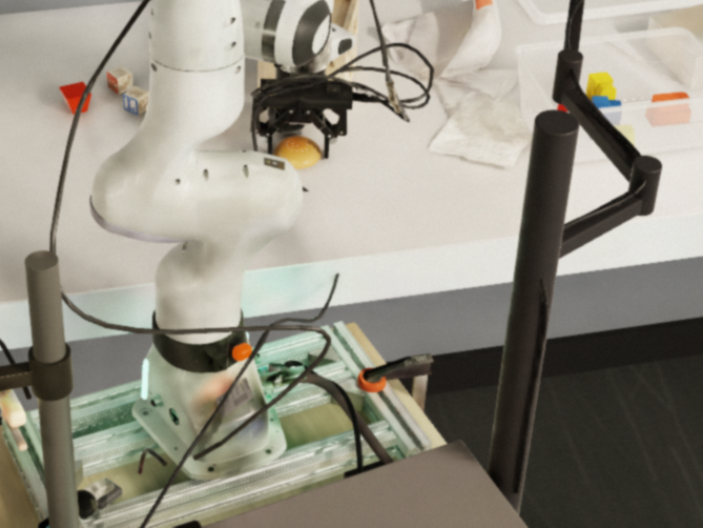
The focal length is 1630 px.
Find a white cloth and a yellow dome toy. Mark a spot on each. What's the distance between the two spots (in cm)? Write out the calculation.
White cloth: pixel (469, 123), depth ≈ 258.3 cm
Yellow dome toy: pixel (302, 154), depth ≈ 248.3 cm
Gap in the image plane ≈ 27.0 cm
Depth gap = 258.3 - 248.3 = 10.0 cm
Distance = √(gap in the image plane² + depth gap²) = √(27.0² + 10.0²) = 28.8 cm
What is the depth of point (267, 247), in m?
2.33
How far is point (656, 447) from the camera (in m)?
3.50
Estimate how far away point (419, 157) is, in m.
2.51
